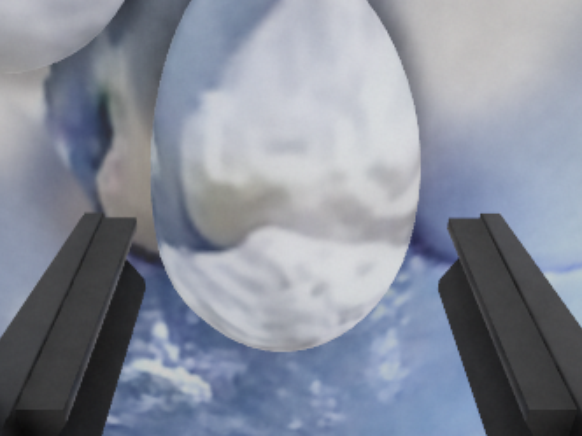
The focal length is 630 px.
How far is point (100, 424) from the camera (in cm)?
11.8
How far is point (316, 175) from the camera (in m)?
0.163
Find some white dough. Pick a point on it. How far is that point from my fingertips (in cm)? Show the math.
Where the fingertips would meet: pixel (291, 229), depth ≈ 16.0 cm
White dough: pixel (272, 147), depth ≈ 15.9 cm
Ahead = object depth - fingertip depth = 15.9 - 16.0 = -0.1 cm
Right of the fingertips ≈ -0.5 cm
Down from the fingertips ≈ -2.1 cm
Distance = √(ahead² + right² + down²) = √((-0.1)² + (-0.5)² + (-2.1)²) = 2.2 cm
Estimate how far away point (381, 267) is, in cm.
18.4
